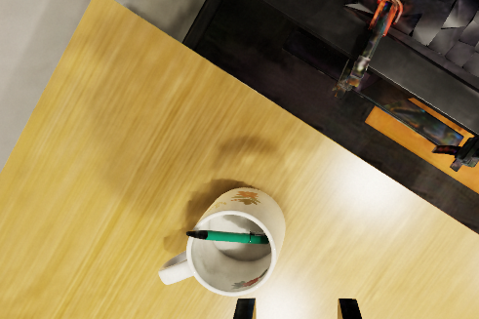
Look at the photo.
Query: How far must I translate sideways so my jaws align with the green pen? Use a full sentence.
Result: The lateral shift required before the jaws line up with the green pen is 56 mm left.
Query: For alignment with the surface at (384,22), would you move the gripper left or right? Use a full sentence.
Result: Compared with the jaws, the surface at (384,22) is off to the right.
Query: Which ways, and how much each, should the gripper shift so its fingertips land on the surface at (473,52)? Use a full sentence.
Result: In gripper coordinates, the offset from the fingertips to the surface at (473,52) is 223 mm right, 120 mm up and 342 mm forward.
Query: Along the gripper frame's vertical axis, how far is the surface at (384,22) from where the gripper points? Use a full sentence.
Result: In the gripper's frame, the surface at (384,22) sits relative to its pointing line, up or down, at 153 mm up.
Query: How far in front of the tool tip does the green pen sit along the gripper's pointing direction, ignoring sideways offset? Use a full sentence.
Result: The along-axis distance from the fingertips to the green pen works out to 235 mm.
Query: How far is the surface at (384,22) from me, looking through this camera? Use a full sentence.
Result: Relative to the camera, the surface at (384,22) sits at a depth of 441 mm.
